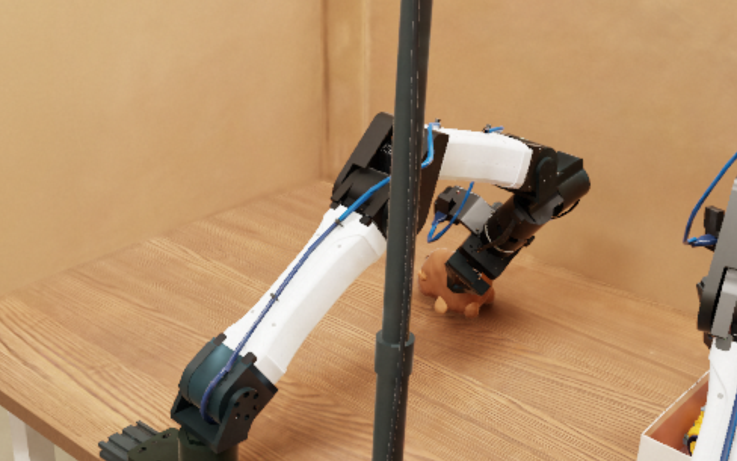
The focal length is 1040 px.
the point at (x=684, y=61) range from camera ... 1.42 m
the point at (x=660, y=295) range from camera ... 1.56 m
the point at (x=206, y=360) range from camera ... 1.06 m
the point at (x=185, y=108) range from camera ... 1.66 m
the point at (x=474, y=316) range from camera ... 1.49 m
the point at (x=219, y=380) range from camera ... 1.03 m
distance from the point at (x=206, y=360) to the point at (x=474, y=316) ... 0.54 m
